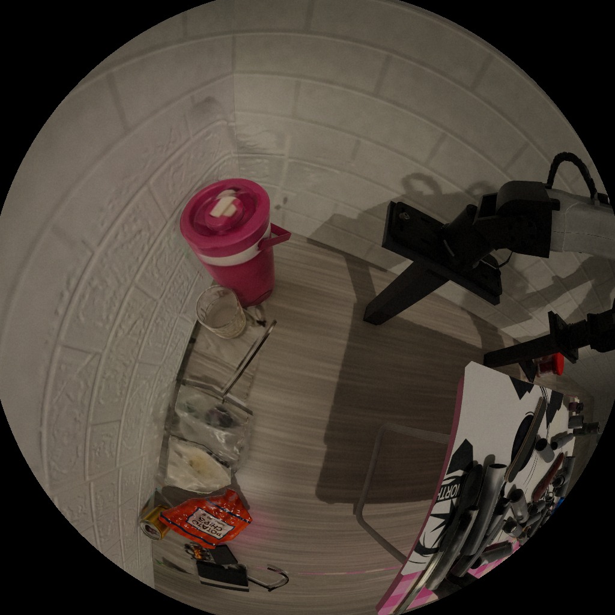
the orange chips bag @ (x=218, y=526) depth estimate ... 27 centimetres.
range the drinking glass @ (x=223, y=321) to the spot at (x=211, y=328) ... 10 centimetres.
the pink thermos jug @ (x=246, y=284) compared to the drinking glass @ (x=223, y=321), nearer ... The pink thermos jug.
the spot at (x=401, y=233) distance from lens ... 23 centimetres.
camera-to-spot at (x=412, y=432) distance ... 34 centimetres.
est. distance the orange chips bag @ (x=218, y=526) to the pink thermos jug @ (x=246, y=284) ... 52 centimetres.
